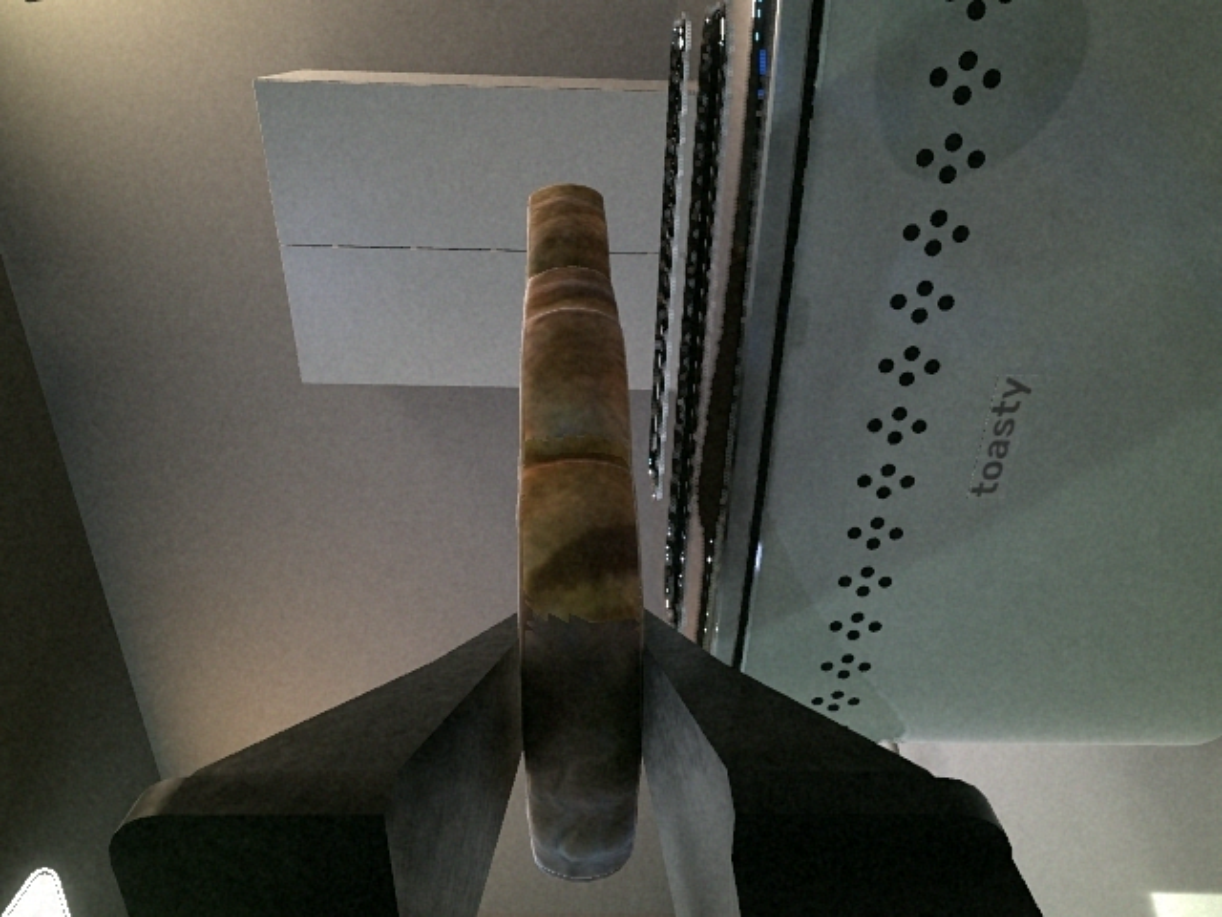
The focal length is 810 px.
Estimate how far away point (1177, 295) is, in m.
0.181
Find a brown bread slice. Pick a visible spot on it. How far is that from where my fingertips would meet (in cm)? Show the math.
Where the fingertips would meet: at (585, 617), depth ≈ 16.2 cm
Brown bread slice: at (579, 593), depth ≈ 12.7 cm
Ahead = object depth - fingertip depth = 12.7 - 16.2 = -3.5 cm
Right of the fingertips ≈ 0.0 cm
Down from the fingertips ≈ -1.1 cm
Distance = sqrt(ahead^2 + right^2 + down^2) = sqrt((-3.5)^2 + 0.0^2 + (-1.1)^2) = 3.7 cm
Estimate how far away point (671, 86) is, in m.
0.304
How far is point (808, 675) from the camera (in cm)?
23.1
